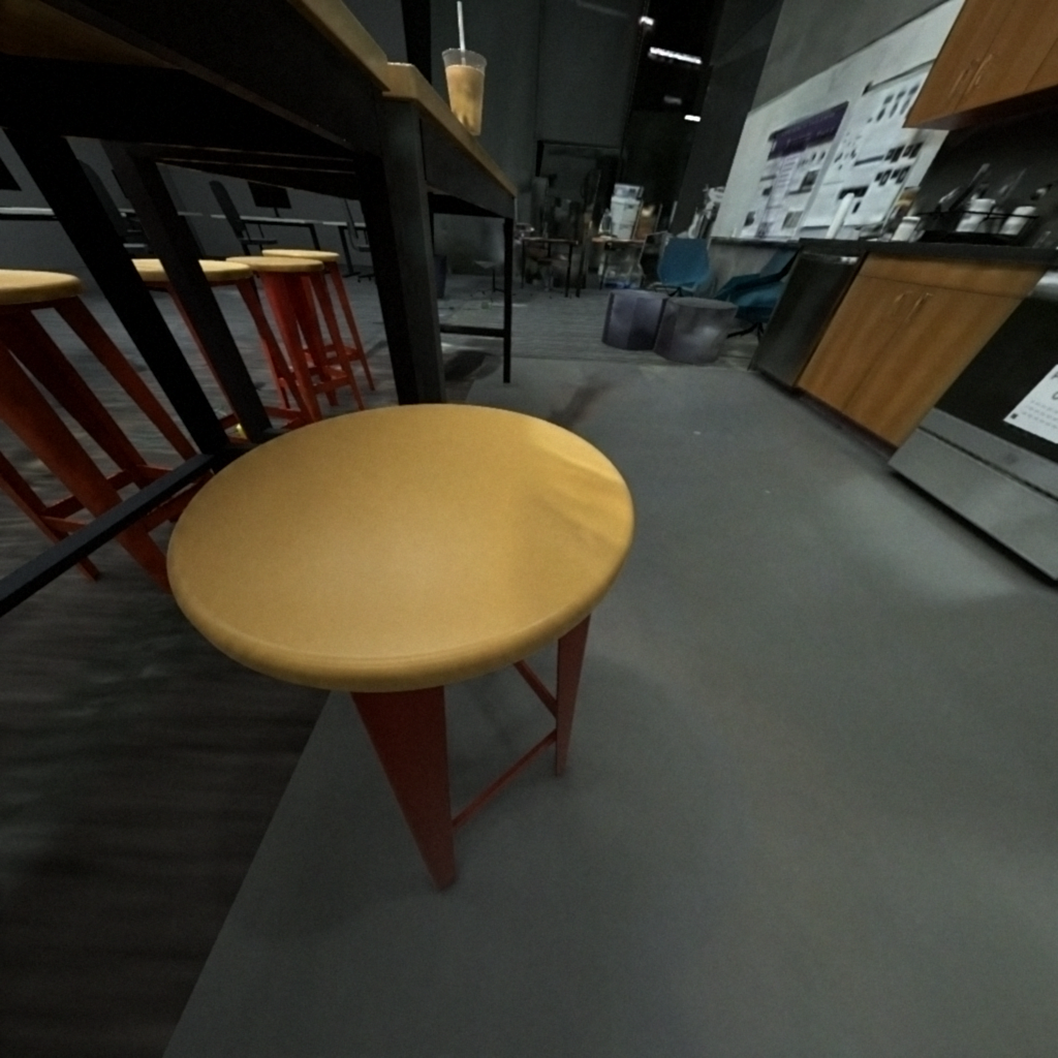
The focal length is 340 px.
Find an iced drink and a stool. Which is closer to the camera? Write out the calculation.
Iced drink: pixel (458, 71), depth ~ 78.2 cm
Stool: pixel (22, 400), depth ~ 67.2 cm
Comparison: 67.2 < 78.2
Closer: stool
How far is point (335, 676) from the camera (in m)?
0.164
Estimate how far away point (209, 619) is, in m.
0.178
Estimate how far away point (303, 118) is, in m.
0.354
